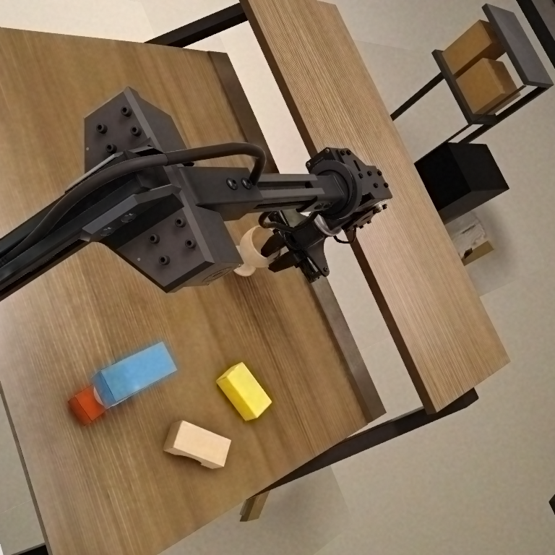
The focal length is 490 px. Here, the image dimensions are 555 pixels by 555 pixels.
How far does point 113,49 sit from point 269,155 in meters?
0.269

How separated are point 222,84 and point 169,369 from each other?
1.728 feet

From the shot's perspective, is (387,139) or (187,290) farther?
(387,139)

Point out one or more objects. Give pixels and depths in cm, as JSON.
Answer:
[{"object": "long yellow block", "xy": [246, 403], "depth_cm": 57.0}, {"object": "natural wood arch block", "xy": [207, 446], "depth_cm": 52.3}, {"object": "red block", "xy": [87, 402], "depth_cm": 47.3}, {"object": "blue block", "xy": [126, 373], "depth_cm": 41.3}]

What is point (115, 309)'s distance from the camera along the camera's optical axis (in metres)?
0.554

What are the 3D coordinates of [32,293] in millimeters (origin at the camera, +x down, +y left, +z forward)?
(17, 253, 510)

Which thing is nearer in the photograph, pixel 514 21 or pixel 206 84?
pixel 206 84

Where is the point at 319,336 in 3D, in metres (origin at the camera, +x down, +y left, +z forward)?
(0.084, -0.059, 0.706)

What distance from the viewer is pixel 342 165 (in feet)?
1.346

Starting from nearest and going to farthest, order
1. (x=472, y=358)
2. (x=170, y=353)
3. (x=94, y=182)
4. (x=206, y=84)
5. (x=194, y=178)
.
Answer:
(x=94, y=182)
(x=194, y=178)
(x=170, y=353)
(x=472, y=358)
(x=206, y=84)

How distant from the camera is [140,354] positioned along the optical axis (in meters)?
0.427

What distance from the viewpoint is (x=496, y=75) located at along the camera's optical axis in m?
1.759

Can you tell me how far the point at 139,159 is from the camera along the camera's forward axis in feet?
0.731

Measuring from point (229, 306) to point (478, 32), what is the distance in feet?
5.324

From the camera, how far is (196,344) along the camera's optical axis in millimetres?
594

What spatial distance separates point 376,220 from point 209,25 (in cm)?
39.8

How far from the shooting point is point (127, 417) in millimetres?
517

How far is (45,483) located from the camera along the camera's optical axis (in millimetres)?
455
